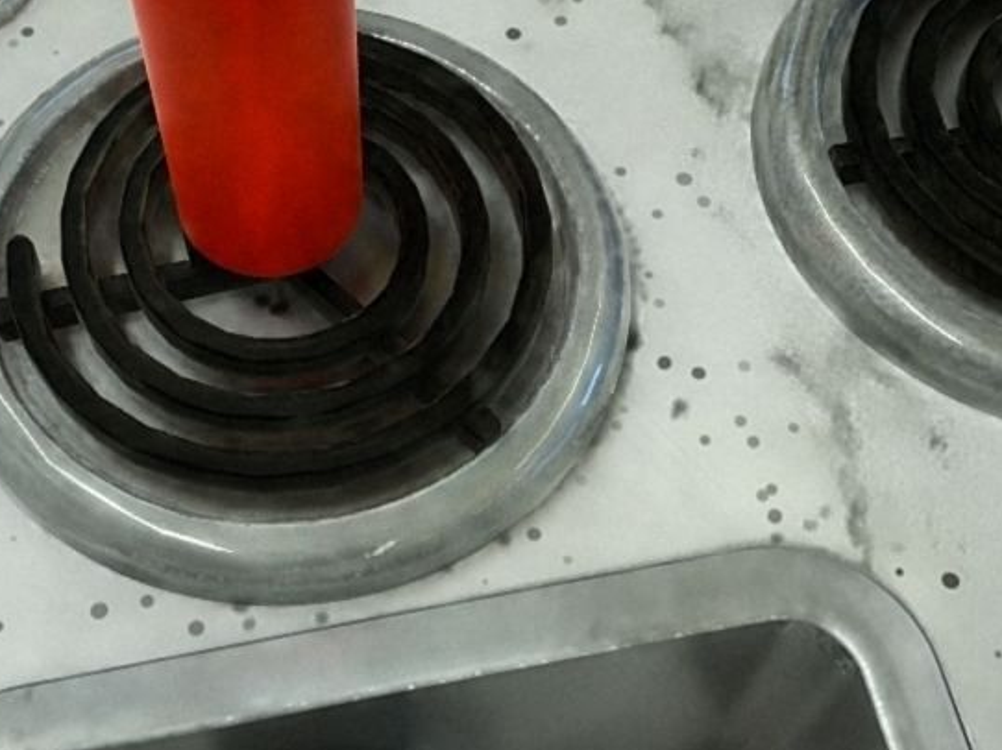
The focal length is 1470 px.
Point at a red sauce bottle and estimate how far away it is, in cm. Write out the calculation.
Location: (243, 126)
Endpoints: (138, 34), (356, 25)
Size in the image = √((356 - 138)² + (34 - 25)²) = 218 px
Real size ≈ 3.3 cm
Distance from the camera = focal length · real size / size in the image = 1470 · 3.3 / 218 = 22.3 cm
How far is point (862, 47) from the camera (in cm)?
29.6
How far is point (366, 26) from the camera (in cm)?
30.6
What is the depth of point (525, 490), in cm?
26.5
